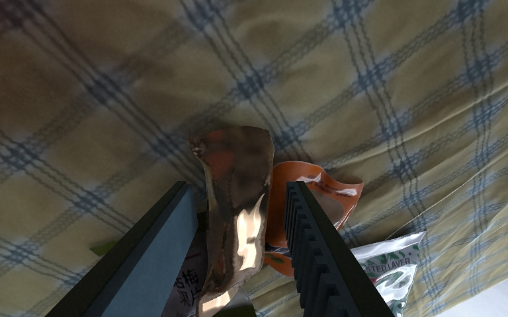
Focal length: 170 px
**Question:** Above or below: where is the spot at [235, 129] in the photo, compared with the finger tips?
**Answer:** above

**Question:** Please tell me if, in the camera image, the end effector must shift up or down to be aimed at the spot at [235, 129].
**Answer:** up

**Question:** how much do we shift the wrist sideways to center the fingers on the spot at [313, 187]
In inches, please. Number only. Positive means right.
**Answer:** 1.6

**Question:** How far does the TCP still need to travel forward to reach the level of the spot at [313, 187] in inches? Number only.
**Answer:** 0.8

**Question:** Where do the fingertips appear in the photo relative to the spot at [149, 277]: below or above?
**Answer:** above

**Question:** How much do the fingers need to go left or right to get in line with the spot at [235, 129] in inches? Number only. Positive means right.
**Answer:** -0.1

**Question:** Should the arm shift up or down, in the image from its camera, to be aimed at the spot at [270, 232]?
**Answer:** down

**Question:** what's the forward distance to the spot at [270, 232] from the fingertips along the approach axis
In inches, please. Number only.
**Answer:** 0.5

